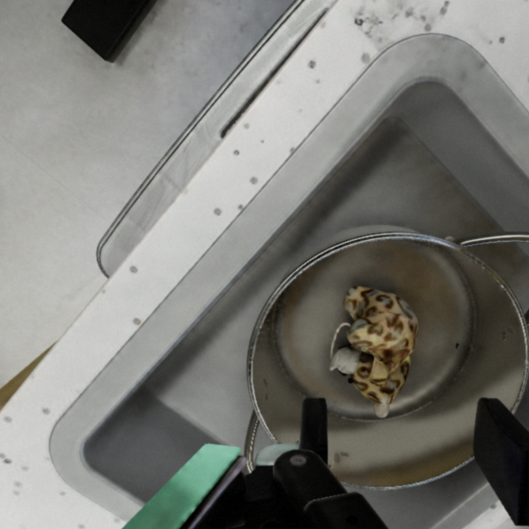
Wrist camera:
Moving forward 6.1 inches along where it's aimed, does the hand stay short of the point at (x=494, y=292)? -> No.
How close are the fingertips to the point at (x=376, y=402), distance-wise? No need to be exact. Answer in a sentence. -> The straight-line distance between the gripper tips and the point at (x=376, y=402) is 4 inches.
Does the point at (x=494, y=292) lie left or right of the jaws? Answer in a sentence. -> In this image, the point at (x=494, y=292) sits on the gripper's right.
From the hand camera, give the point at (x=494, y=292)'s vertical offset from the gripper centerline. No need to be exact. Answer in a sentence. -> In the wrist view, the vertical jog that puts the tool tip in line with the point at (x=494, y=292) is 1 inch up.
